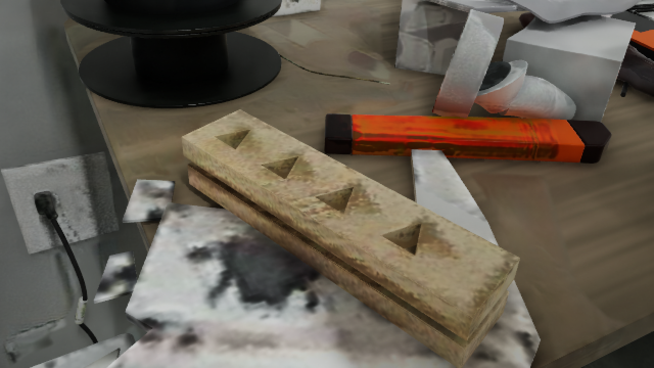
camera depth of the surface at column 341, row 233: 31.5 cm
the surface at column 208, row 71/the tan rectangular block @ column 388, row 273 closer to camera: The tan rectangular block @ column 388, row 273
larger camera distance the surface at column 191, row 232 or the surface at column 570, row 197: The surface at column 570, row 197
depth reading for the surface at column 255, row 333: 30.6 cm
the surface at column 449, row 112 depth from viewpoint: 49.7 cm
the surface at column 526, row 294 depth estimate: 34.7 cm
